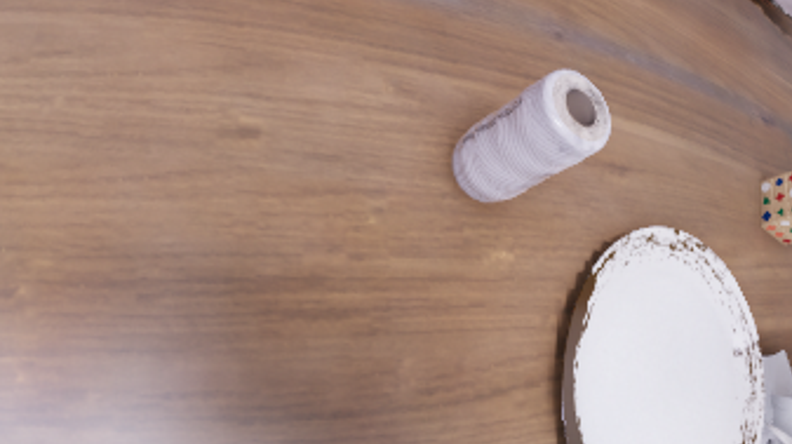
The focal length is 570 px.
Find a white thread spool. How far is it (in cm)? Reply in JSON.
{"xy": [537, 125], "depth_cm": 28.3}
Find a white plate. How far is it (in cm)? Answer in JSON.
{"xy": [696, 393], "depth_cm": 44.0}
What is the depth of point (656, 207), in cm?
45.8
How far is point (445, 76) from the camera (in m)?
0.372
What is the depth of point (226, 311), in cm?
27.5
